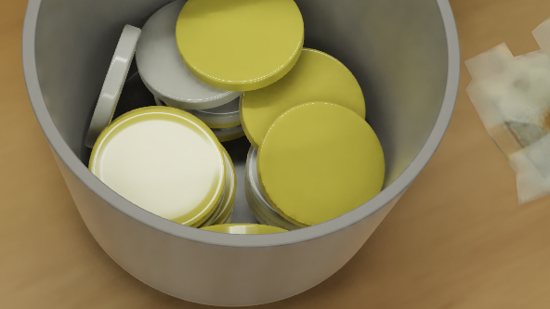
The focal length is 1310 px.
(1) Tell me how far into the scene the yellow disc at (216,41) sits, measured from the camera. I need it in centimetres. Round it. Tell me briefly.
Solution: Close to 29 centimeters.
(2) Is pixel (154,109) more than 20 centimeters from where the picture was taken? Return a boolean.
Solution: true
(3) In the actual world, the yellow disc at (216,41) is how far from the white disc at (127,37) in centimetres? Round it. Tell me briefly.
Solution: Looks like 2 centimeters.
